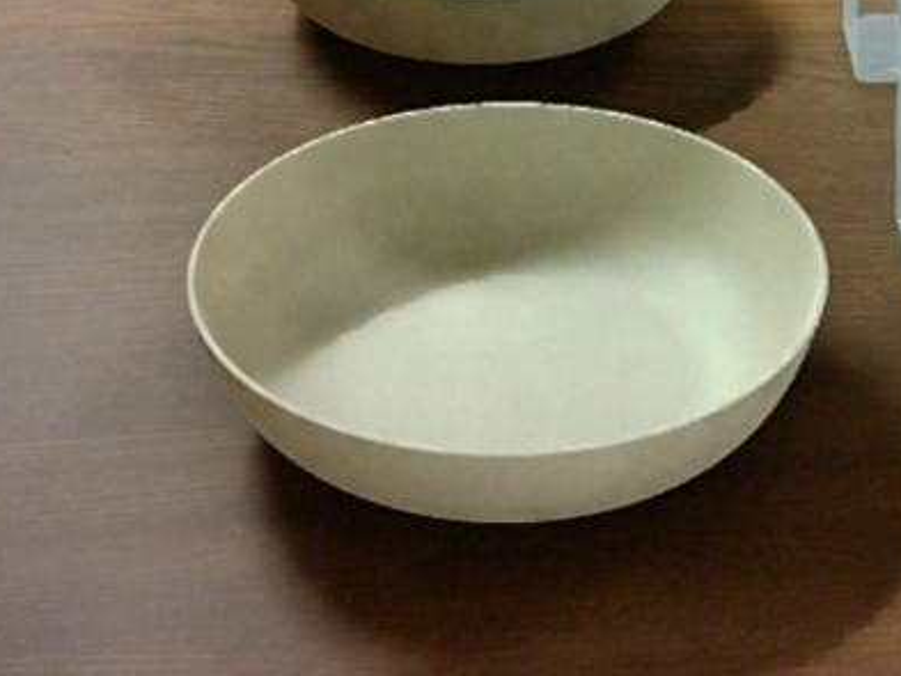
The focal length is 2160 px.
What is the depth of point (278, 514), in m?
0.65
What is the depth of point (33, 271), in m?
0.76
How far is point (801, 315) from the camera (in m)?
0.69
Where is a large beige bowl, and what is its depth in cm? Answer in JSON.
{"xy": [432, 342], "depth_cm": 72.1}
